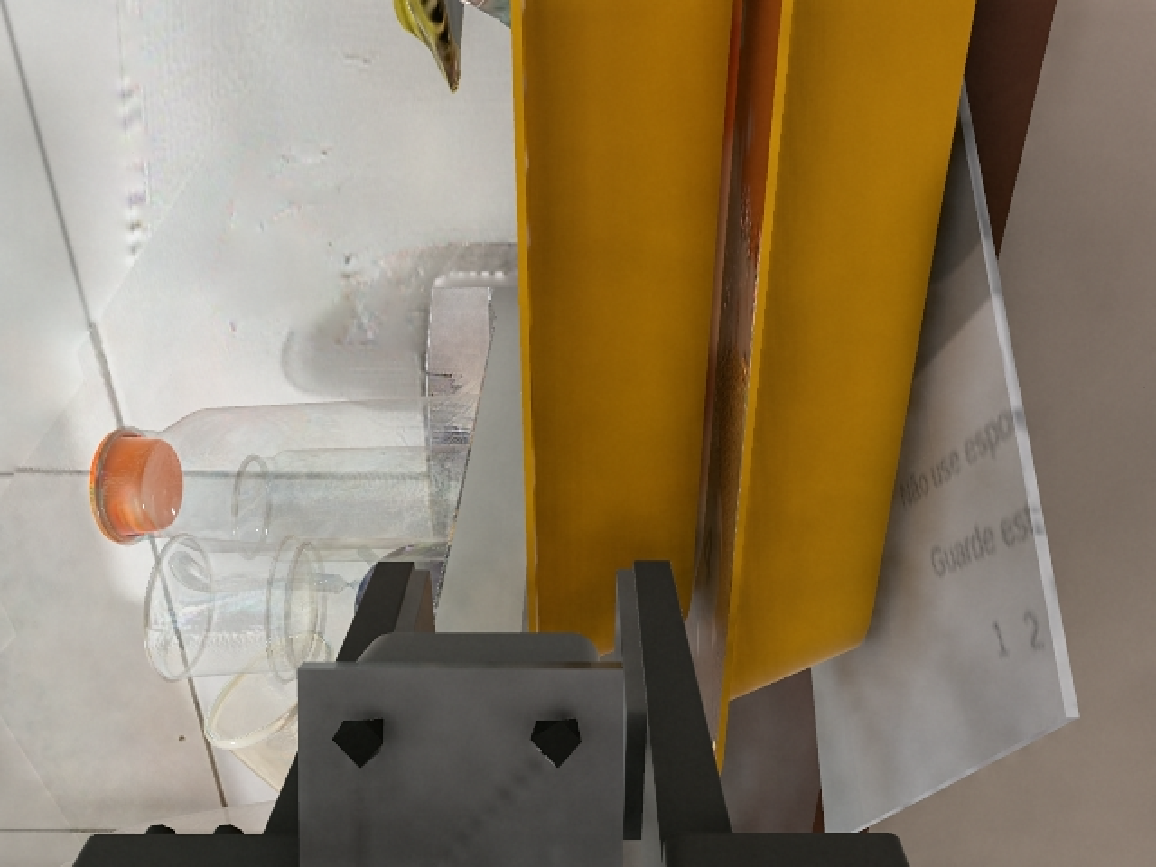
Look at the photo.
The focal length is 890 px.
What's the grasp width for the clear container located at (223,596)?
0.054 meters

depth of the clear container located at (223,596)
0.418 meters

